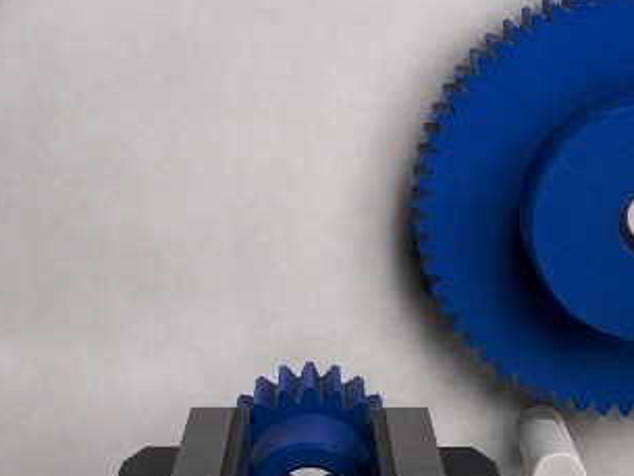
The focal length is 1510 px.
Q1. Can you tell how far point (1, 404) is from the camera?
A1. 0.231 metres

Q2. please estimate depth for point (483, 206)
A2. 0.213 metres

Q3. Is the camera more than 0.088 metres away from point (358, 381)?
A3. Yep

